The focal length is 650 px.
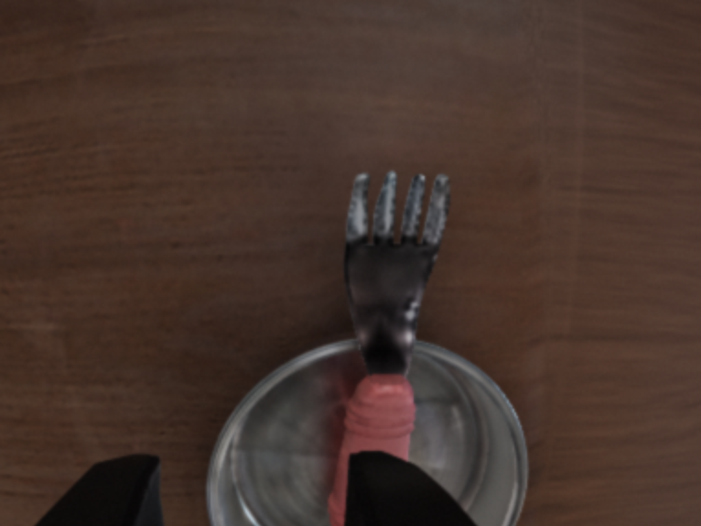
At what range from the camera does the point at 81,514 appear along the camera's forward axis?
8.3cm

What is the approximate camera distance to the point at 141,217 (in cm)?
19.4

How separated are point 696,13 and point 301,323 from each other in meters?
0.183

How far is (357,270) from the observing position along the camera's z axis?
0.172 meters

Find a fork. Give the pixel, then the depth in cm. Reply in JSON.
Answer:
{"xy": [387, 350], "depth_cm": 17.6}

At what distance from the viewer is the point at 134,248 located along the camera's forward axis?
19.5cm

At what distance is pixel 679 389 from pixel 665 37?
0.424ft

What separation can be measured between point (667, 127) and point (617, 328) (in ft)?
0.242

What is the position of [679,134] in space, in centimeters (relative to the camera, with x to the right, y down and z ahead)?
(11.8, -4.8, 21.3)

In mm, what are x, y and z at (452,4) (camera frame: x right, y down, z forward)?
(34, -83, 197)

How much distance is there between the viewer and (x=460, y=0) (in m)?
0.197

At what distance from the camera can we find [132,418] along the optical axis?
20.3 cm

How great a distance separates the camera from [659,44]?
208mm

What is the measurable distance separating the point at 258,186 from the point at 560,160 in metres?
0.099

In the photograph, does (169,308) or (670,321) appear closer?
(169,308)

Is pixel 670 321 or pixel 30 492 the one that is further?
pixel 670 321

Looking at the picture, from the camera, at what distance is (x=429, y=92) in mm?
200
